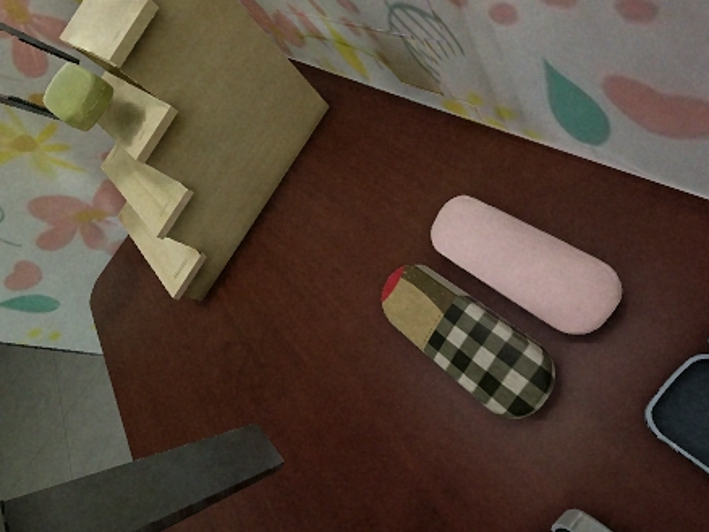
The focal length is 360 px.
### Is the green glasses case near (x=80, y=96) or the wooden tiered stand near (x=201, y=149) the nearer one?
the green glasses case

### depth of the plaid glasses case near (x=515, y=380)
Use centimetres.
25.0 centimeters

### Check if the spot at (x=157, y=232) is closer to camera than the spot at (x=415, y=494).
no

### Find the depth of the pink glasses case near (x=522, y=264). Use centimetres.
27.1 centimeters

